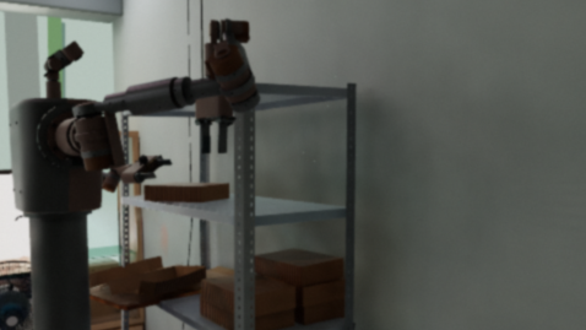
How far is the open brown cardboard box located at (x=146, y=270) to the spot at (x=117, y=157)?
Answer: About 1.24 m, straight-line.
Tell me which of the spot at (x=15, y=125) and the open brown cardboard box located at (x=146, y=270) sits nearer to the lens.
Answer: The spot at (x=15, y=125).
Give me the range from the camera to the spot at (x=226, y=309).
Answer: Maybe 1.63 m.
